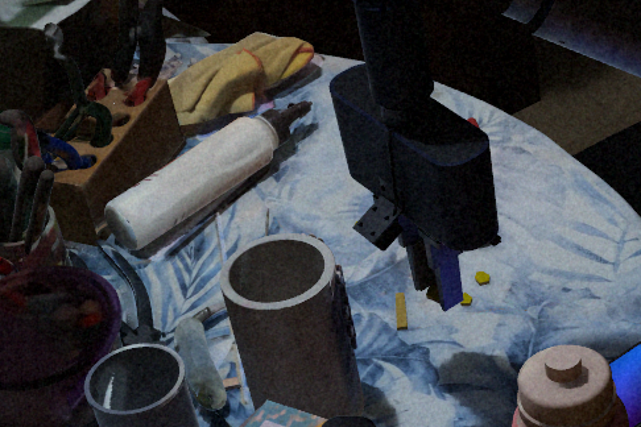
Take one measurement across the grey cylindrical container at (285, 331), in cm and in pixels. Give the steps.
True size ≈ 9.5 cm
Edge pixels: (236, 342), (352, 317)
Size in pixels = √((352 - 236)² + (342 - 317)²) = 119 px
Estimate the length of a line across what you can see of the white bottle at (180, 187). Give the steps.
True size ≈ 18.3 cm
Edge pixels: (113, 233), (268, 129)
Size in pixels = √((268 - 113)² + (233 - 129)²) = 187 px
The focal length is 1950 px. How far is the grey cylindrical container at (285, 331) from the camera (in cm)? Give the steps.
Depth = focal length × true size / size in pixels = 1950 × 9.5 / 119 = 155.7 cm
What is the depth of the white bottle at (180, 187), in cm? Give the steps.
Depth = focal length × true size / size in pixels = 1950 × 18.3 / 187 = 190.8 cm
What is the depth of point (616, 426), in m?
1.293
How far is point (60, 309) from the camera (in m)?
1.666
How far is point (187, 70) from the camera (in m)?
1.992
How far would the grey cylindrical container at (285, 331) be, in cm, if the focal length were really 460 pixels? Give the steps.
Depth = focal length × true size / size in pixels = 460 × 9.5 / 119 = 36.7 cm
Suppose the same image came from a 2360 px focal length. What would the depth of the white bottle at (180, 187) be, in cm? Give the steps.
Depth = focal length × true size / size in pixels = 2360 × 18.3 / 187 = 231.0 cm
